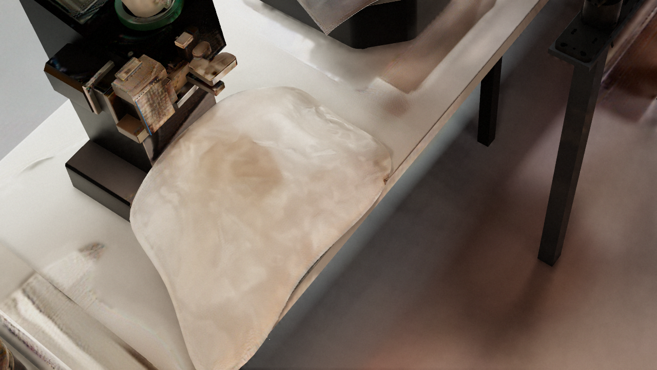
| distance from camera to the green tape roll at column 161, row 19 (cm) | 125 |
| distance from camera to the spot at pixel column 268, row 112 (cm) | 155 |
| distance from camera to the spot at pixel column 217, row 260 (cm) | 141 |
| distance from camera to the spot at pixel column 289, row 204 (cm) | 147 |
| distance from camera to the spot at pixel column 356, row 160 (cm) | 152 |
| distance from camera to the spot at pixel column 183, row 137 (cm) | 150 |
